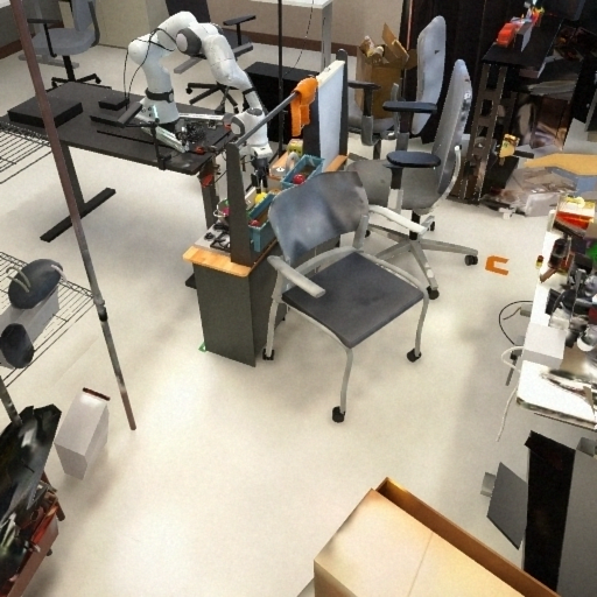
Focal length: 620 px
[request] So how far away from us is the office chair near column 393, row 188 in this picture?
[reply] 2.83 m.
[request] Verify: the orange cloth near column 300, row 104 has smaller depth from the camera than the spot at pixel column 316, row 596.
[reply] Nope.
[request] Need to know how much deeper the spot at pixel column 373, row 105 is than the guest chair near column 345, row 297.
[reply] 1.06 m.
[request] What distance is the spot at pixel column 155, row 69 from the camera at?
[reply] 2.79 m.
